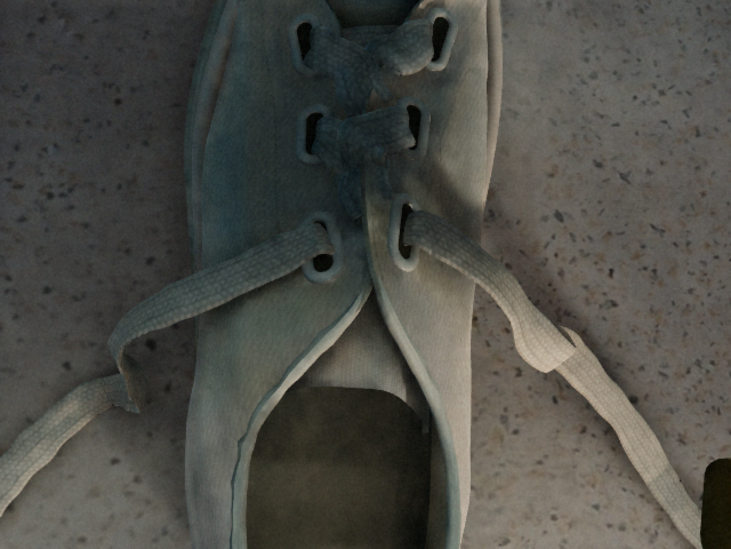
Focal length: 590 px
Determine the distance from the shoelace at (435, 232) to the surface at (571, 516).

Approximately 13.9 centimetres

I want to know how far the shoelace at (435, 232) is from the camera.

Approximately 13.9 centimetres

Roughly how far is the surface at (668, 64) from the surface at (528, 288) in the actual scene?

Approximately 10.9 centimetres

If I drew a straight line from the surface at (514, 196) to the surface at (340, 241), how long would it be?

Approximately 11.0 centimetres

